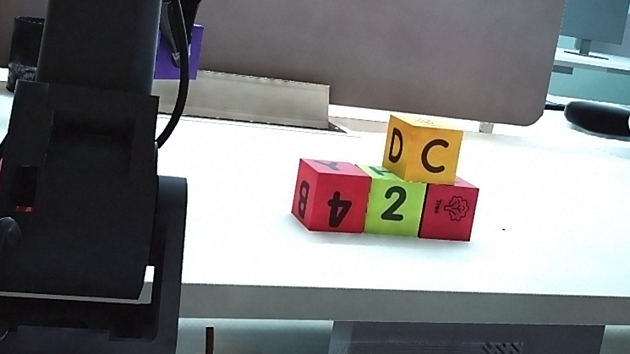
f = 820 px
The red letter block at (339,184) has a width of 68 millimeters.
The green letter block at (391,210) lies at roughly 710 millimeters from the camera.
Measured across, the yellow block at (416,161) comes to 69 millimeters.
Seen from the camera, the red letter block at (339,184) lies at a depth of 691 millimeters.
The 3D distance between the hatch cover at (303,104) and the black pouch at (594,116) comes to 681 millimeters.
